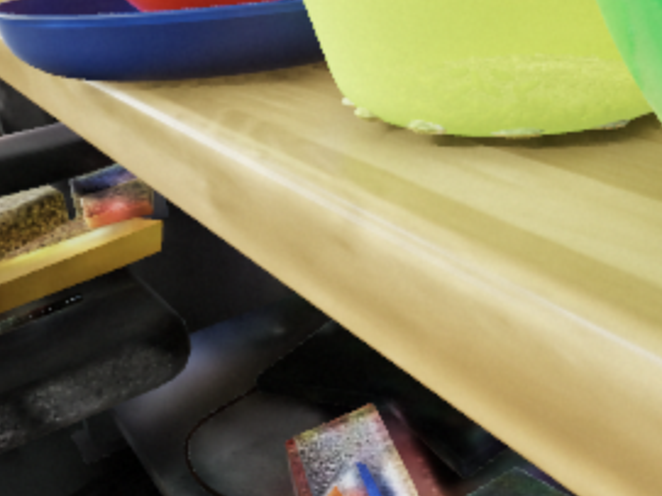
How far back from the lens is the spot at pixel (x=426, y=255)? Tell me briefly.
Close to 14.2 cm.

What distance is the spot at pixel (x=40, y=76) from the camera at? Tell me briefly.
Approximately 38.8 cm.

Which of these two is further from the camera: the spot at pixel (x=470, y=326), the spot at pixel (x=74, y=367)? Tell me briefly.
The spot at pixel (x=74, y=367), it's more distant.

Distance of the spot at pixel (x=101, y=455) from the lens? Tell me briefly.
It's 132.7 cm away.

